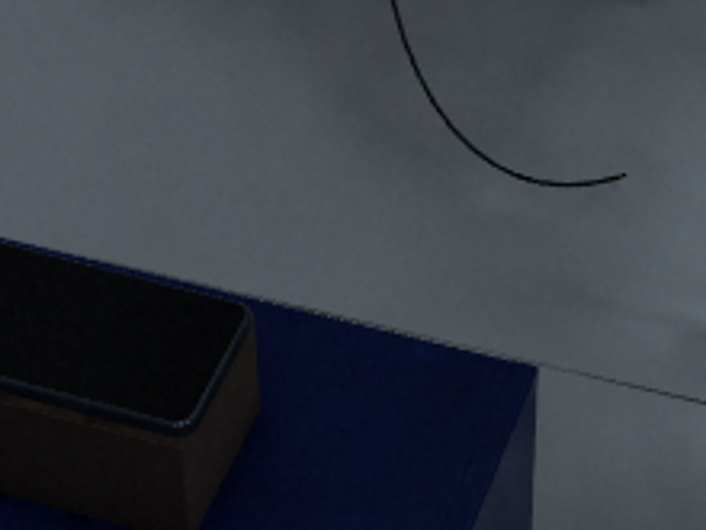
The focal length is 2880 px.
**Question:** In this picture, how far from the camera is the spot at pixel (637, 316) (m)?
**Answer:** 2.50 meters.

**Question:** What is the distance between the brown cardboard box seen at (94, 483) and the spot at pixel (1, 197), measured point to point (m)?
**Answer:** 1.42 meters.

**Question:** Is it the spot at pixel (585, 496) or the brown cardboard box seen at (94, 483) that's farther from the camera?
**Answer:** The spot at pixel (585, 496).

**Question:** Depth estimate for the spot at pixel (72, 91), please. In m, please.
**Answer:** 2.72 meters.

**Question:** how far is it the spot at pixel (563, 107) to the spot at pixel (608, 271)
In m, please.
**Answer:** 0.22 meters.

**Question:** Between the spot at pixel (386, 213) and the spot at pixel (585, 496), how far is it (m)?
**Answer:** 0.37 meters.

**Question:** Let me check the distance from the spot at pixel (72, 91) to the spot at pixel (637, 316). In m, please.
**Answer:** 0.59 meters.

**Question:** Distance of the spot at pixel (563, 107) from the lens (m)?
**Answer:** 2.69 meters.

